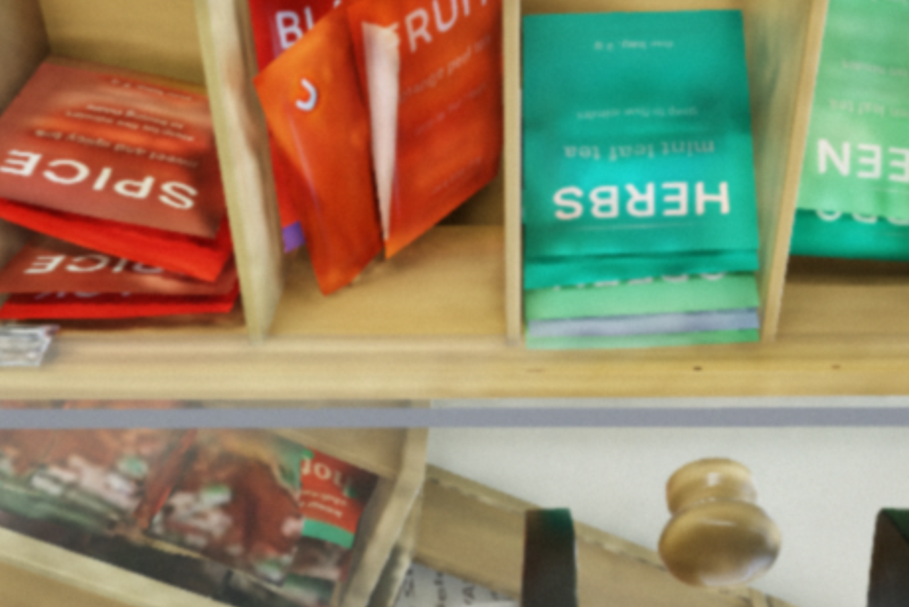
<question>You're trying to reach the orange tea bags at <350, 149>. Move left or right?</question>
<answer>left</answer>
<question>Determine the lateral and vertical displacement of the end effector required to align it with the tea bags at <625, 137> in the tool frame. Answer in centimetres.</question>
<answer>0.2 left / 5.7 up</answer>
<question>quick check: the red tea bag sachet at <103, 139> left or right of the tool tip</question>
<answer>left</answer>
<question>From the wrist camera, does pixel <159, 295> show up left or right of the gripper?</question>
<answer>left</answer>
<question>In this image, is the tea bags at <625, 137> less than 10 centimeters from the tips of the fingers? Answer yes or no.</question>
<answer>no</answer>
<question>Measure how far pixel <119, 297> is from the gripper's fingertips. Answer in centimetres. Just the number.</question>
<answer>18.7</answer>
